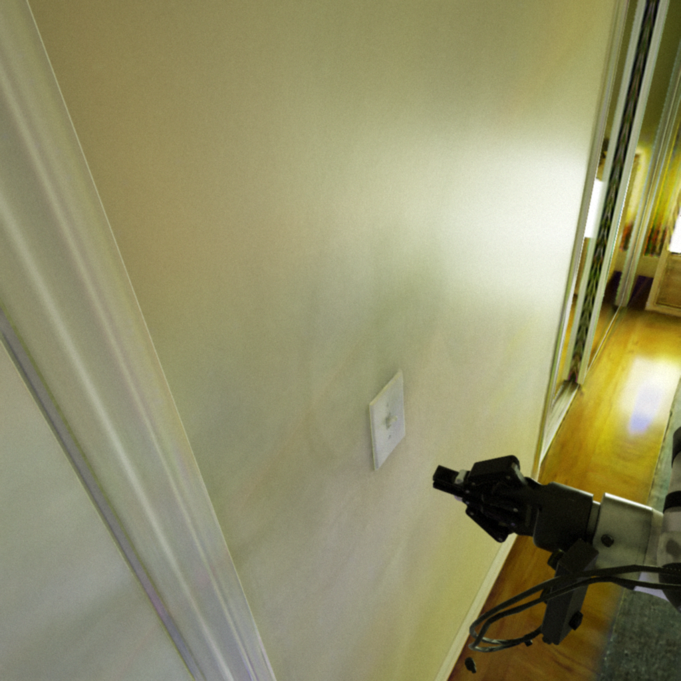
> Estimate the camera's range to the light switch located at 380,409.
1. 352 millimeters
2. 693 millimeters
2.
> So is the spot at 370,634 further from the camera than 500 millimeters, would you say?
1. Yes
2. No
1.
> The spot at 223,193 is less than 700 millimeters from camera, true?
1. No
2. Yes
2.
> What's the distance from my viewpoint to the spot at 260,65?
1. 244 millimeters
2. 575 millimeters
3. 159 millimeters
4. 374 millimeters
4.
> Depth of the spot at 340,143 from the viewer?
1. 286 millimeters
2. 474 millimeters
2.
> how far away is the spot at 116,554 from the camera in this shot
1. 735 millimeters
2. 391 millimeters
2.
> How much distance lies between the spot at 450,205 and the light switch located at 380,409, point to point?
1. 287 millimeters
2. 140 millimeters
1.
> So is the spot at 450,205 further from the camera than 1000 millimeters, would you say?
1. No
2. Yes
1.
